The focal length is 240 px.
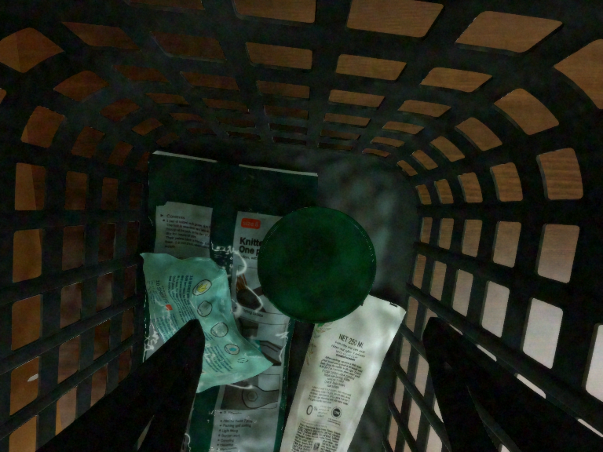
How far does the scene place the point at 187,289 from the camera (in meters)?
0.166

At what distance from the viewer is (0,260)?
11.2 centimetres

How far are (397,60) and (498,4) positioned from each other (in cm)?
2.9

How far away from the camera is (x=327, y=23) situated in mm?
74

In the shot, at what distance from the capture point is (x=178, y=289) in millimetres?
167

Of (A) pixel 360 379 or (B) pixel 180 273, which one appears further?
(A) pixel 360 379

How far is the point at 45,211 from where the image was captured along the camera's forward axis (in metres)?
0.127

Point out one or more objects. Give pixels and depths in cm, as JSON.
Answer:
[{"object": "grey plastic basket", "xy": [400, 225], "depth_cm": 21.5}]

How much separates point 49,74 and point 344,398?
0.278 m

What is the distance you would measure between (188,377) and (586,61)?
0.405 meters

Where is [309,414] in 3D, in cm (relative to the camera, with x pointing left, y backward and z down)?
(-0.7, -19.7, 15.5)

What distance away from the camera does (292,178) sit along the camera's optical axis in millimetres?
198

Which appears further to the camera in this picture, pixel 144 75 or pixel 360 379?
pixel 144 75

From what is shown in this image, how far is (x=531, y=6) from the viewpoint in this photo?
6.1 cm

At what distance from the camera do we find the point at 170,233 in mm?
205

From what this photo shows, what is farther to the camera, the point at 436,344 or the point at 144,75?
the point at 144,75

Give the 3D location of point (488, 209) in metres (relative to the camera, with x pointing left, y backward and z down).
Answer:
(-0.102, -0.131, -0.009)

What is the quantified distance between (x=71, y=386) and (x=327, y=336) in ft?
0.579
